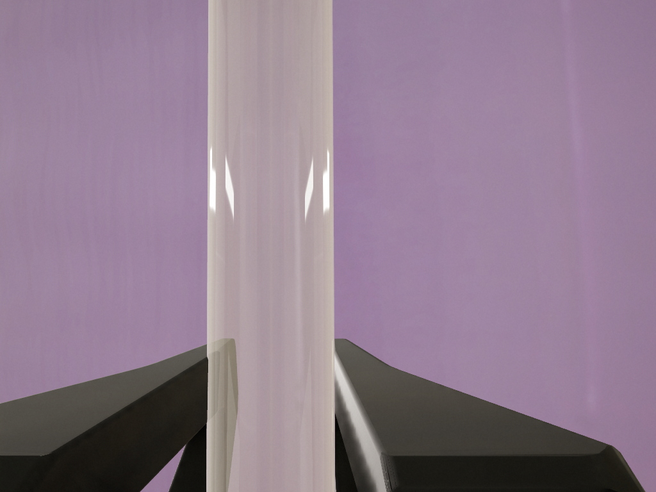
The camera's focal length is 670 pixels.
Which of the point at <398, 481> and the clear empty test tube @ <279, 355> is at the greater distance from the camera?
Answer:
the clear empty test tube @ <279, 355>
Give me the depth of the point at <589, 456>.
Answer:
4.9 cm
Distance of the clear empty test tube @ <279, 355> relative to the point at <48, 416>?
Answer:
3.6 cm
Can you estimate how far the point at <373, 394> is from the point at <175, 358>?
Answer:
3.7 cm
